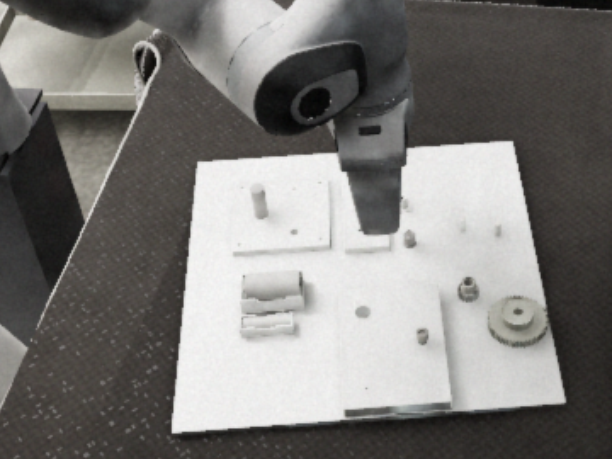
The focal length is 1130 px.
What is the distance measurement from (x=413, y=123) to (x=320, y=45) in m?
0.451

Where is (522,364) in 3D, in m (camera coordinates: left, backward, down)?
(-0.218, -1.136, 0.136)

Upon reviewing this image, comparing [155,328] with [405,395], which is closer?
[405,395]

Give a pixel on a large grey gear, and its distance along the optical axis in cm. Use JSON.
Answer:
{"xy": [517, 315], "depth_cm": 115.4}

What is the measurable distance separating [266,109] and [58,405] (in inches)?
15.55

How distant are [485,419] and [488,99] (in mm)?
483

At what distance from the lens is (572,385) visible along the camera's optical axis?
111.8cm

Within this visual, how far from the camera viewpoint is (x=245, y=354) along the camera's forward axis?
1.181m

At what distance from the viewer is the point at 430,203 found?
130.5cm

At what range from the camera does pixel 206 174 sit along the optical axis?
1.373 m

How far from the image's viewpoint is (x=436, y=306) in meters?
1.181

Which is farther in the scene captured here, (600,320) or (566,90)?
(566,90)

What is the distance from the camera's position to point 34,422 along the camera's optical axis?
1.158 m

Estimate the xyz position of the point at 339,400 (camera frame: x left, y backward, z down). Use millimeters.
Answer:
(-33, -1130, 168)

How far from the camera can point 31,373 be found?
1201 millimetres

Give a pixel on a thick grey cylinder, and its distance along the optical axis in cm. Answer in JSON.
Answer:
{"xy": [264, 281], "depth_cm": 120.3}

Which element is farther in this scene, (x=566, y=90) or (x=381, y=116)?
(x=566, y=90)

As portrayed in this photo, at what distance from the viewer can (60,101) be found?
256.9 cm

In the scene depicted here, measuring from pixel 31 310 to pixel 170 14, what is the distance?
718 millimetres
